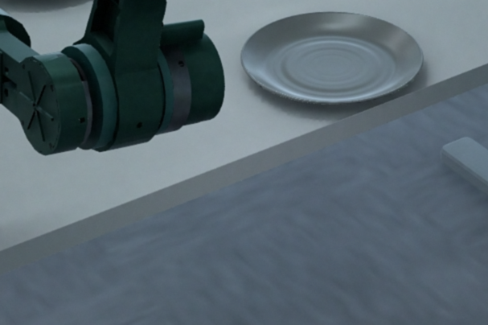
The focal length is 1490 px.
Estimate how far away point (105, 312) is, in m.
2.342
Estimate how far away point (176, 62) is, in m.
0.952
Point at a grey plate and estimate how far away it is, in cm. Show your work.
Location: (344, 41)
Edges: (240, 57), (423, 57)
Size in pixels = 423 − 240 = 183 px
Actual size ≈ 18.3 cm
Distance = focal length × actual size ÷ size in pixels = 1490 × 18.3 ÷ 183 = 149.0 cm
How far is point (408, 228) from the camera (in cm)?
253.6
